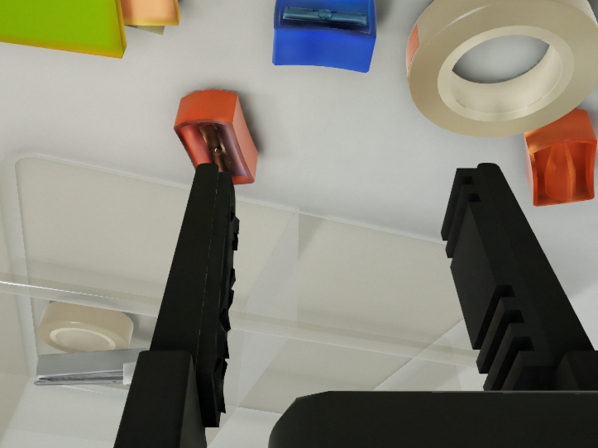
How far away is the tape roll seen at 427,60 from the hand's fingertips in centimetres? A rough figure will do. Roughly 7 cm
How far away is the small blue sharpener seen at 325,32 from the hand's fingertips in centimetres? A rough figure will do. Roughly 6 cm
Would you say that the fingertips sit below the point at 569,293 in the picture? No
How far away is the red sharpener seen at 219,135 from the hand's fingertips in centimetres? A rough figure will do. Roughly 9 cm
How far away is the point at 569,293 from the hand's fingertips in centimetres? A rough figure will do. Roughly 21 cm
